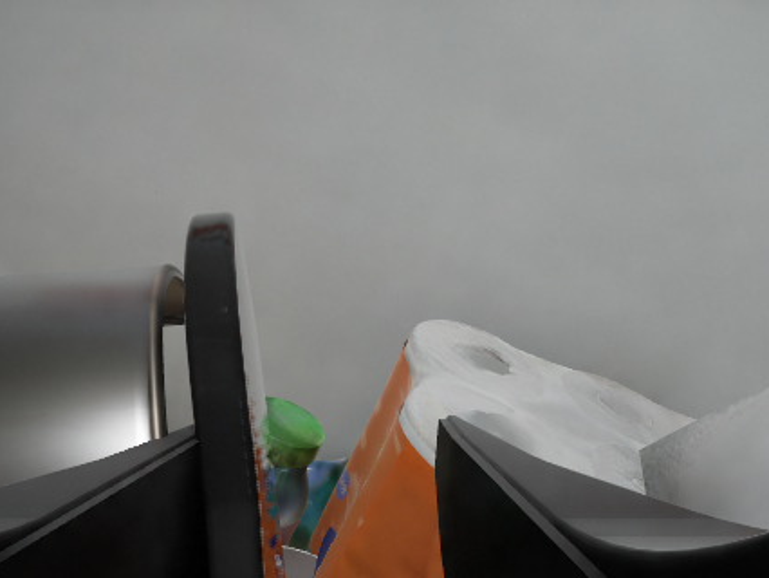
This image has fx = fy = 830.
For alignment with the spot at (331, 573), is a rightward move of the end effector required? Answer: no
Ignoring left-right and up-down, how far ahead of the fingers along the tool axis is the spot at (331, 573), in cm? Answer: About 18 cm.
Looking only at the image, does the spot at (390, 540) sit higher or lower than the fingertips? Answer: Lower.
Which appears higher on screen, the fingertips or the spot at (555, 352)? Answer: The spot at (555, 352).
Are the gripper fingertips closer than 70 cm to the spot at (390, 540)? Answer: yes
